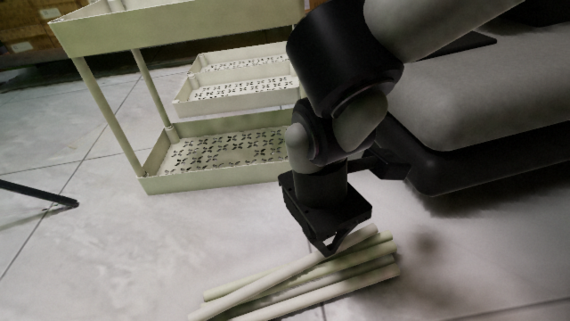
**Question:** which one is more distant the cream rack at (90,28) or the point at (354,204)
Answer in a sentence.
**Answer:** The cream rack at (90,28) is more distant.

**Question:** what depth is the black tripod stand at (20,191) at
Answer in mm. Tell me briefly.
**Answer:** Maybe 551 millimeters.

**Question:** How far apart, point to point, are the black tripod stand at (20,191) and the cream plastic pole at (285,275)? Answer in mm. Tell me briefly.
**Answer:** Somewhere around 513 millimeters.

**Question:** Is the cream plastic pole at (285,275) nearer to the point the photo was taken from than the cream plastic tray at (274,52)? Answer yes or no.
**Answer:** yes

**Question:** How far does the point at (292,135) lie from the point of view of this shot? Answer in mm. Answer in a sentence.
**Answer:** That's 238 millimeters.

